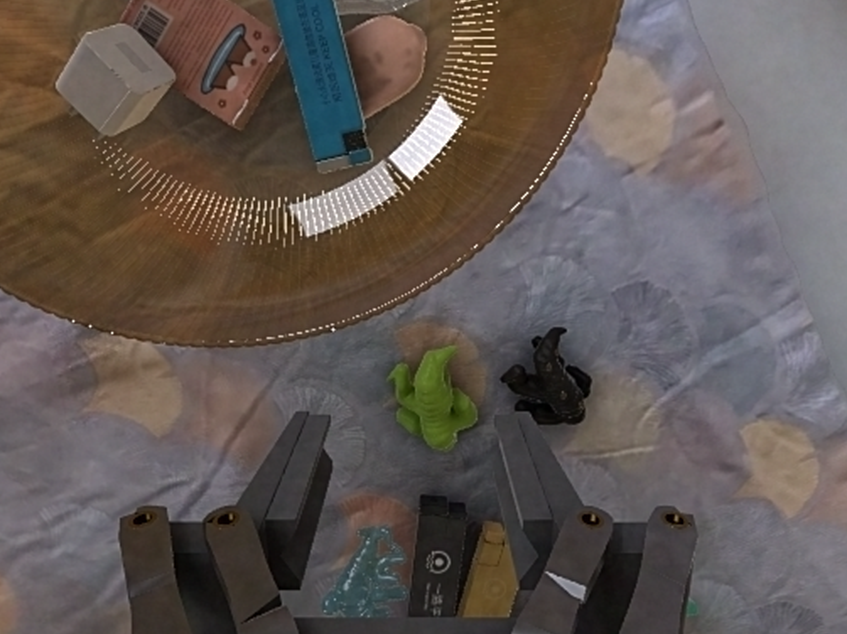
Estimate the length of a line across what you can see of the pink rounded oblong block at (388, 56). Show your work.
Actual size ≈ 3.3 cm
Opposite edges: (379, 17), (399, 97)
Size in the image = sqrt((399 - 379)^2 + (97 - 17)^2) = 82 px
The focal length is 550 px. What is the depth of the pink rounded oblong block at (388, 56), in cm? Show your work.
Depth = focal length * actual size / size in the image = 550 * 3.3 / 82 = 22.1 cm
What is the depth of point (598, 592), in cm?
12.6
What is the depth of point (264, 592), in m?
0.106
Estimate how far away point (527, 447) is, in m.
0.168
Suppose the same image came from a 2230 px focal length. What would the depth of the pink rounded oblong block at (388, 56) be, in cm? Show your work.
Depth = focal length * actual size / size in the image = 2230 * 3.3 / 82 = 89.7 cm
